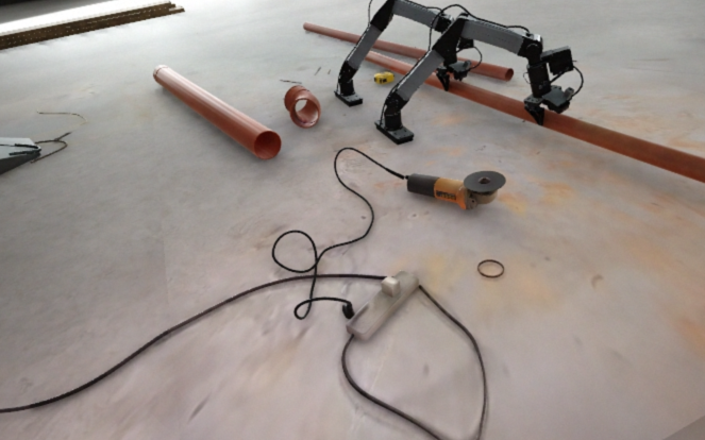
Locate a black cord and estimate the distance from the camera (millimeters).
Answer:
[349, 315], 929 millimeters

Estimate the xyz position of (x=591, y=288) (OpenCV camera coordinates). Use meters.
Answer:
(0.498, 0.142, 0.927)

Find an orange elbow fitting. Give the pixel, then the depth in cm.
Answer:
(303, 118), 187.8 cm

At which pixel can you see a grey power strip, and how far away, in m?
[384, 307], 0.925 m

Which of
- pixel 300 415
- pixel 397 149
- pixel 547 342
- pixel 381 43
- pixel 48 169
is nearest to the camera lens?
pixel 300 415

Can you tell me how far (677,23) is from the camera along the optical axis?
2.37 metres

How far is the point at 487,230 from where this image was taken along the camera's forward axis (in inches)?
44.46

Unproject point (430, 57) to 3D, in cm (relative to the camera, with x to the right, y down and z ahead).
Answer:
(24.9, -52.1, 143.6)

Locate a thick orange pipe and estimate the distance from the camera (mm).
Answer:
(233, 120), 1703 mm

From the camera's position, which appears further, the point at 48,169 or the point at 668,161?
the point at 48,169

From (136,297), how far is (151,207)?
0.43 metres

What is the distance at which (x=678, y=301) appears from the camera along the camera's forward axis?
2.861 ft

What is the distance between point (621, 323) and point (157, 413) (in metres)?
0.88

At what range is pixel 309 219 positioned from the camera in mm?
1269

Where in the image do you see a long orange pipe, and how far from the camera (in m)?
[615,139], 1.254 m

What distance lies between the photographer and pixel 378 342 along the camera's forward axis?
88.2 centimetres

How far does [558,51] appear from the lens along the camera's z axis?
4.297 feet

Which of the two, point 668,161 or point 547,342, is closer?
point 547,342

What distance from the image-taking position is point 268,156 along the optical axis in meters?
1.63

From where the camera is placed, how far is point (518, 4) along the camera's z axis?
126.21 inches

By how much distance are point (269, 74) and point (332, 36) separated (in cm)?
74.2

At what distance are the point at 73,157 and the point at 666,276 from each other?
2.06 m

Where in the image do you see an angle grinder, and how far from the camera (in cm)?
[479, 184], 113.6 cm
